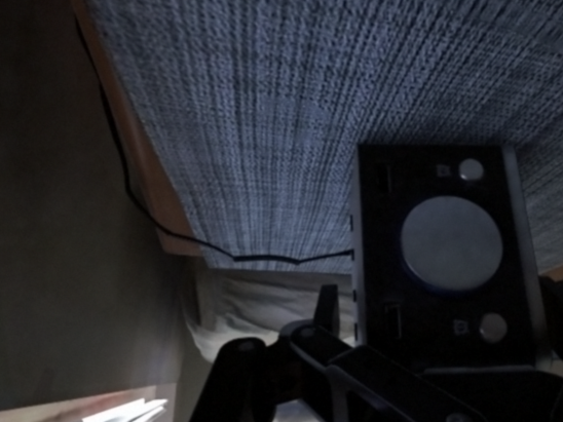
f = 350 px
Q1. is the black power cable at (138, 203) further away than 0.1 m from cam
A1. yep

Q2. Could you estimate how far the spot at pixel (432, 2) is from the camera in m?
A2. ~0.101 m

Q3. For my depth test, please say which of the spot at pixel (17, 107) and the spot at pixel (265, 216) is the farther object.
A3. the spot at pixel (17, 107)

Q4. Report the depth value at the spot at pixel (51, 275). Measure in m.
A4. ~0.324 m

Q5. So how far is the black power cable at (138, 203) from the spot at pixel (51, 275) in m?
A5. ~0.172 m

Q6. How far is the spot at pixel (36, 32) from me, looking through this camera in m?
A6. ~0.302 m

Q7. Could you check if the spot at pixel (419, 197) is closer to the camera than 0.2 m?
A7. yep

